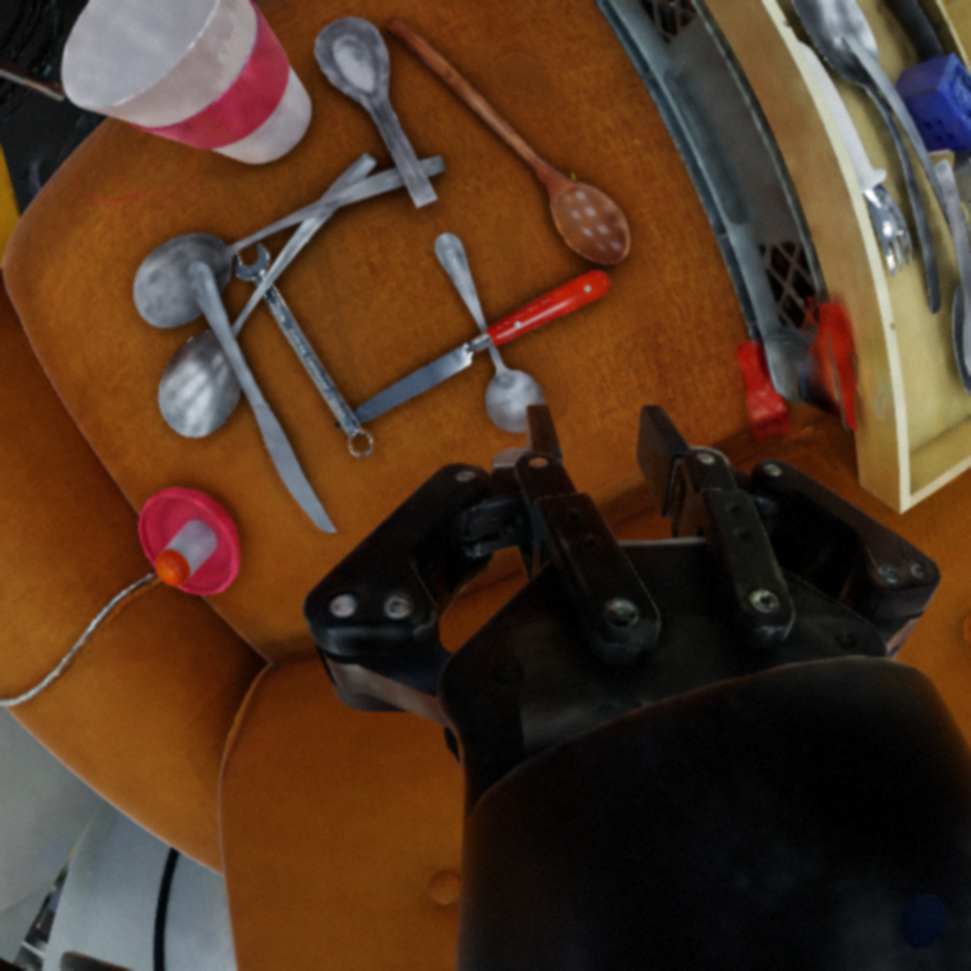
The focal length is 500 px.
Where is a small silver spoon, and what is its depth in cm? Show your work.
Location: (512, 387)
Edge pixels: (487, 412), (522, 371)
Apparent size = √((522 − 487)² + (412 − 371)²) = 54 px
Actual size ≈ 3.7 cm
Depth = focal length × actual size / apparent size = 500 × 3.7 / 54 = 34.3 cm
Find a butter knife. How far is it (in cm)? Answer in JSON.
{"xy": [208, 301], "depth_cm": 28.2}
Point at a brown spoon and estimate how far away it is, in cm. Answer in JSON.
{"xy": [595, 217], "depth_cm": 29.0}
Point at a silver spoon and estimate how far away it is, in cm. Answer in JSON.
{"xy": [187, 384], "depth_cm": 31.8}
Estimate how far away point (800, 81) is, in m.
0.136
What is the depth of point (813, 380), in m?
0.263
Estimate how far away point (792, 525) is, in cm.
11.8
